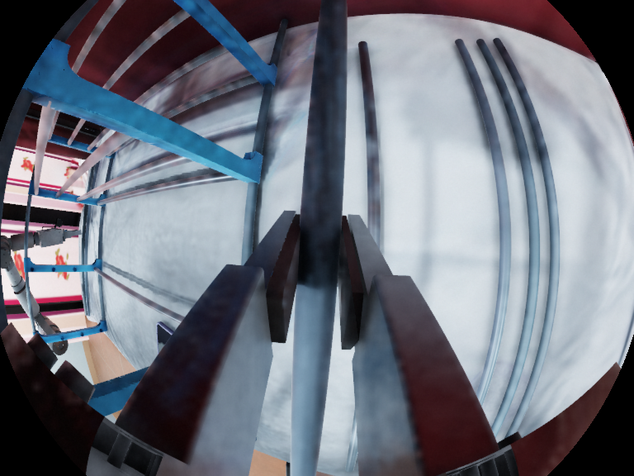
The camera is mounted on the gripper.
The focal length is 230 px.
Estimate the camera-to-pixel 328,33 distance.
6.1 centimetres
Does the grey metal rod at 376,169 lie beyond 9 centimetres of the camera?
yes
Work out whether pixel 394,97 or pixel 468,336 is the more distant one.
pixel 394,97
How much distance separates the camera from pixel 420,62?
19.9 centimetres
